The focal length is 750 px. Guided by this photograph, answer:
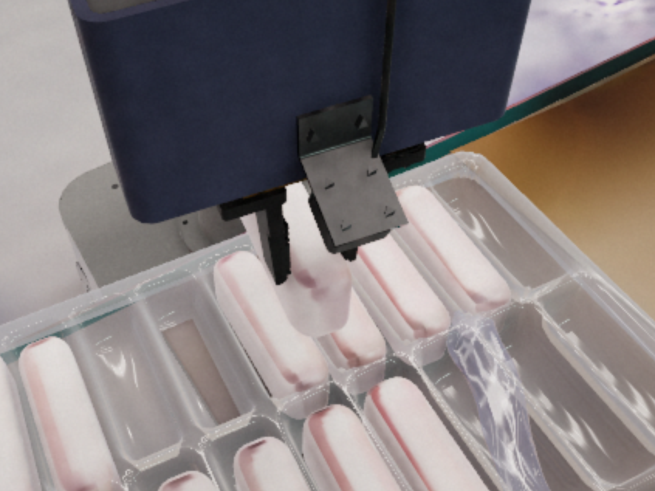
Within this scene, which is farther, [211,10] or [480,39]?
[480,39]

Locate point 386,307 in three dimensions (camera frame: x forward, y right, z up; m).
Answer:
(0.444, 0.033, -0.036)

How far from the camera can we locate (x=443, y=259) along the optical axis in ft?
1.516

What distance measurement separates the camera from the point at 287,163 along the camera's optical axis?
0.874 feet

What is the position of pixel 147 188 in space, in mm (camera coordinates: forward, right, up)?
(248, -60, 19)

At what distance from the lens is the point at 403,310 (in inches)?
17.15

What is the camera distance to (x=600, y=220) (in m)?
0.531

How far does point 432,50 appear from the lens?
257 millimetres

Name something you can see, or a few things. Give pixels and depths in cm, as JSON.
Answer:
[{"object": "crumpled plastic bag", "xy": [500, 426], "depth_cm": 39.7}]

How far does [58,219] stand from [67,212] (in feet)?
1.498

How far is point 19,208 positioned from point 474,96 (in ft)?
5.179

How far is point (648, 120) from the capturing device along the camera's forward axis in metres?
0.599

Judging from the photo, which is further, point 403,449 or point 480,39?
point 403,449

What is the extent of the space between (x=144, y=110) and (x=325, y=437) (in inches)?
8.46

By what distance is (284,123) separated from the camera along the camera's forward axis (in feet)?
0.827

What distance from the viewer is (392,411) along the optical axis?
0.392 metres

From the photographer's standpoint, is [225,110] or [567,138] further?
[567,138]

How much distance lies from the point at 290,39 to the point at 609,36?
2.055 metres
